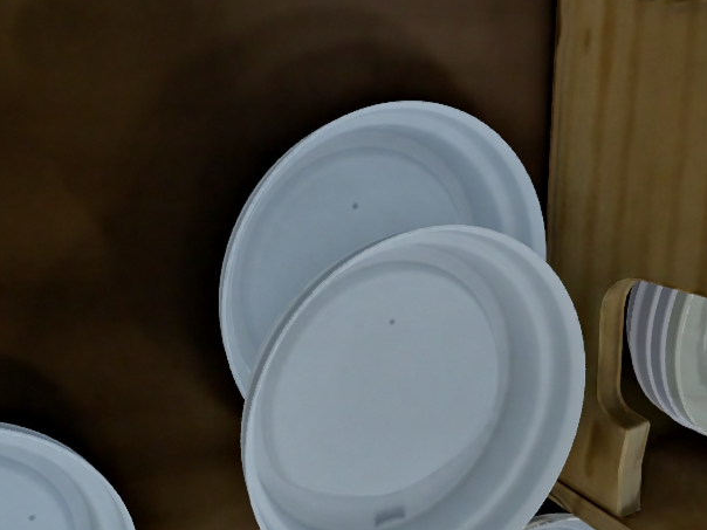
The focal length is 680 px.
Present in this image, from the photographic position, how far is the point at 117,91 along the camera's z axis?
143 mm

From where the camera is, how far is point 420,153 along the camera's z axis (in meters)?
0.183

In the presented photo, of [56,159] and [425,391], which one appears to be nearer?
[56,159]

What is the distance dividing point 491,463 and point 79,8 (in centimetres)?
15.0

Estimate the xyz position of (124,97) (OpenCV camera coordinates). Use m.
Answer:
(-0.050, -0.036, 0.144)

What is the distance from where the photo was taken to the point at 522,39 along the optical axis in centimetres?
19.3

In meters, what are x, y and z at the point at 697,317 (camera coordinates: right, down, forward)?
(0.104, 0.017, 0.225)

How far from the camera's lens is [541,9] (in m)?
0.194

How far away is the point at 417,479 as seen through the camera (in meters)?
0.177

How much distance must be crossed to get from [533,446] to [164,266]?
0.106m

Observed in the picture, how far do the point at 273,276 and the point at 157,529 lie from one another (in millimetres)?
73

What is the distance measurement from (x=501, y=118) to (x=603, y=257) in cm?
4.6

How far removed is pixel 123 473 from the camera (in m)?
0.161

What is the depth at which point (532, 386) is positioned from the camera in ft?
0.602

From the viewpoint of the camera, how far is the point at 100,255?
14.8 centimetres

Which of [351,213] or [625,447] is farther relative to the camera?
[625,447]

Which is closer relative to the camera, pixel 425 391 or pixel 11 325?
pixel 11 325
